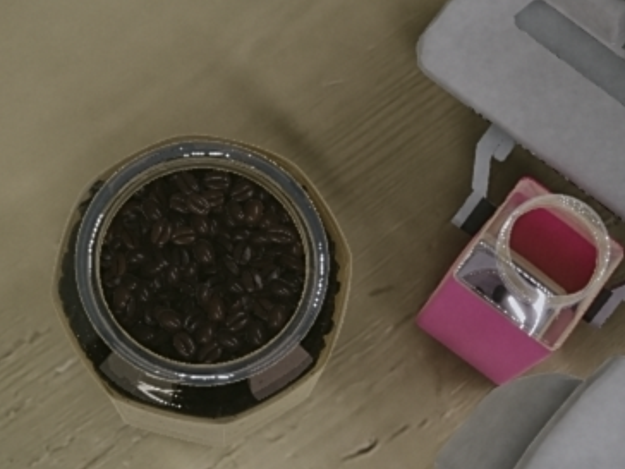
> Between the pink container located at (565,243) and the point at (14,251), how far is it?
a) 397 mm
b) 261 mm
b
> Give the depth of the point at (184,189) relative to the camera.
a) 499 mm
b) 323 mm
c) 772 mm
a
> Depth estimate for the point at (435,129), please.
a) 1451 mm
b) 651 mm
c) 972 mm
b
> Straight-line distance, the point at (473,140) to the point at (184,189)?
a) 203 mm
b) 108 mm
a
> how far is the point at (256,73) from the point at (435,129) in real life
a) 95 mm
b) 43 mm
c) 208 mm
a
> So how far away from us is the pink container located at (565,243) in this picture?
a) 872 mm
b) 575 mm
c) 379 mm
b
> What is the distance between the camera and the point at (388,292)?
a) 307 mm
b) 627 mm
b
